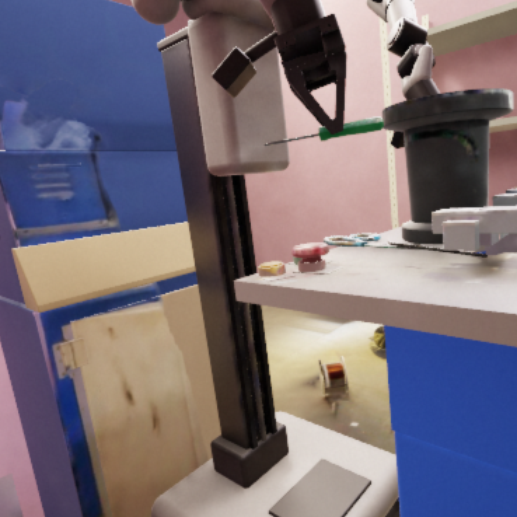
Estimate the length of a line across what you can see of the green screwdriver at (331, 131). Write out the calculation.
Physical size: about 13.6 cm
Opposite edges: (265, 144), (383, 122)
Size in the image = sqrt((383 - 265)^2 + (144 - 122)^2) = 120 px
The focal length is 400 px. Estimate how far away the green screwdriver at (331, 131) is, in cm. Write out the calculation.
Distance from the camera = focal length * physical size / size in the image = 400 * 13.6 / 120 = 45.3 cm
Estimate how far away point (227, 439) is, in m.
1.021
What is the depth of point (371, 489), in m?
0.930
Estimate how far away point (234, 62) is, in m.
0.432
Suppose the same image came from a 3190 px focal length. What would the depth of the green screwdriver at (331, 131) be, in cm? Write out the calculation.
Distance from the camera = focal length * physical size / size in the image = 3190 * 13.6 / 120 = 361.5 cm
